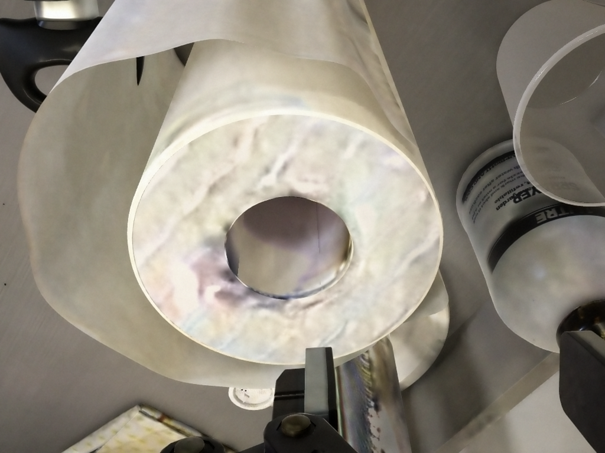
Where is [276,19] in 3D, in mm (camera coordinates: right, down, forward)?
(-8, -66, 203)

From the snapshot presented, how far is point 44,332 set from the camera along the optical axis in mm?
607

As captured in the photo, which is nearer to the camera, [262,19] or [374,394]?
[262,19]

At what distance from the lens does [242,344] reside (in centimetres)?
23.5

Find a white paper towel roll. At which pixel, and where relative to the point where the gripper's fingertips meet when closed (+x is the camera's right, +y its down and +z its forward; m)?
[126,208], offset (-0.118, -0.044, 0.135)

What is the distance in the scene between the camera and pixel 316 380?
5.36 inches

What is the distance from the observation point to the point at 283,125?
0.186 meters

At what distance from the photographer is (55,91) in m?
0.208

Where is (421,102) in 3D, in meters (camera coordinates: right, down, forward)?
(0.090, -0.093, 0.481)

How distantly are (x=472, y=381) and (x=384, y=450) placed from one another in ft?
0.558

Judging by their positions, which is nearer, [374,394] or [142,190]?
[142,190]

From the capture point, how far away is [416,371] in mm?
616

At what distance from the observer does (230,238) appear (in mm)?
224

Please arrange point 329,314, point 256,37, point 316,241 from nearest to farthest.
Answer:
point 256,37, point 329,314, point 316,241

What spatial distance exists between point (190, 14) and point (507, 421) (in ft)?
1.463

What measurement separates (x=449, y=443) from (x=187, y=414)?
0.278m

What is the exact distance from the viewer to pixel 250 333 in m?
0.232

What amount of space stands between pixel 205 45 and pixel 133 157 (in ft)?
0.285
